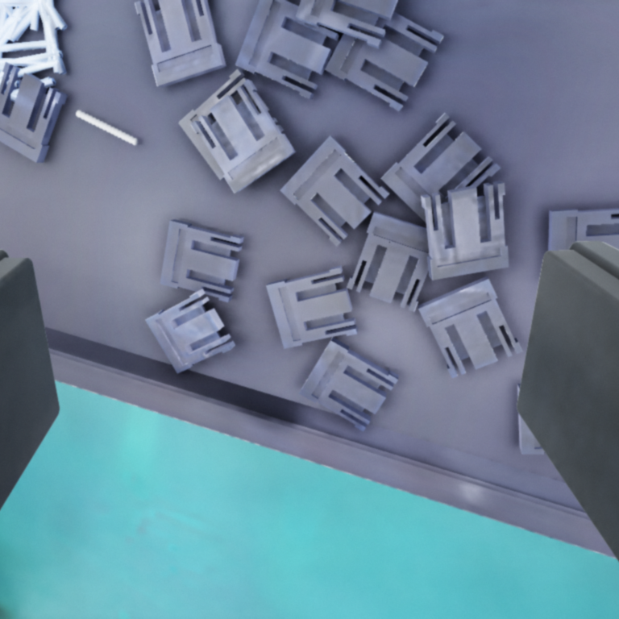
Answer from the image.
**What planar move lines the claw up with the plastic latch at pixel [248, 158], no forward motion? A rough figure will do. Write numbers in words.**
Left by one centimetre, then up by one centimetre.

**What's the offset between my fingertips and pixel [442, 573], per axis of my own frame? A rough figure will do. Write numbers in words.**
Right by five centimetres, then down by twelve centimetres, then forward by seven centimetres.

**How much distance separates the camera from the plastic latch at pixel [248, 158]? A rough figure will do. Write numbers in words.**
Fifteen centimetres.

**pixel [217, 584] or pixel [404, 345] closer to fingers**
Pixel [404, 345].

